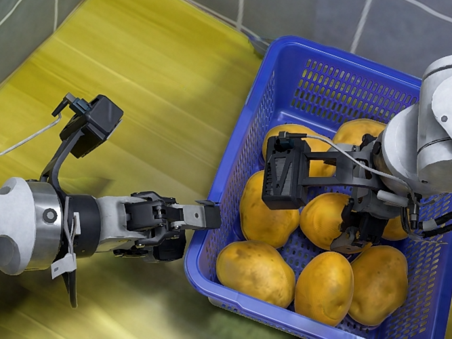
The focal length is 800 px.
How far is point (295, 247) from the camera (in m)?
0.911
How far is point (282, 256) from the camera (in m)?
0.901
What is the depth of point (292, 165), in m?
0.742
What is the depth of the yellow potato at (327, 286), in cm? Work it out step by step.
Actual span ≈ 5.7 cm
Edges: (299, 276), (352, 296)
Span in pixels = sqrt((352 - 299)^2 + (296 - 276)^2) = 57 px
Distance from the camera = focal length * actual span / span in pixels = 800 * 5.7 / 57 = 80.0 cm
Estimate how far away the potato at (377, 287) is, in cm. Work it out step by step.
Actual span ≈ 8.7 cm
Edges: (376, 325), (380, 245)
Span in pixels = sqrt((380 - 376)^2 + (325 - 245)^2) = 80 px
Distance from the camera = focal length * actual span / span in pixels = 800 * 8.7 / 80 = 87.0 cm
